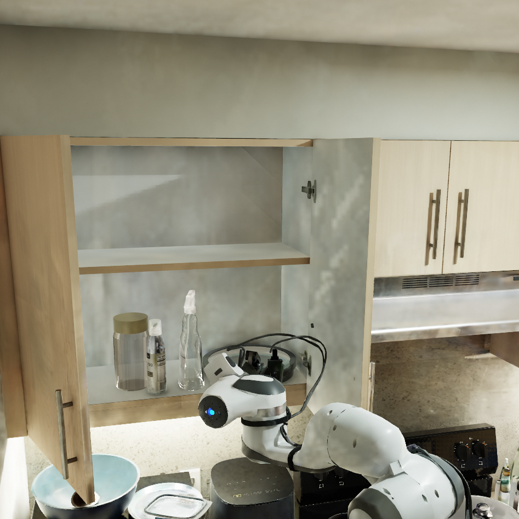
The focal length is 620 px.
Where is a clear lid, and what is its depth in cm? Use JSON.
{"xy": [172, 512], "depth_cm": 179.6}
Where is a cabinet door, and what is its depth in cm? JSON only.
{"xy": [46, 408], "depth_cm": 145.6}
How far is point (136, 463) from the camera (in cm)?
203.6
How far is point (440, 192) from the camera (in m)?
1.755
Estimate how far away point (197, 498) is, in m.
1.835
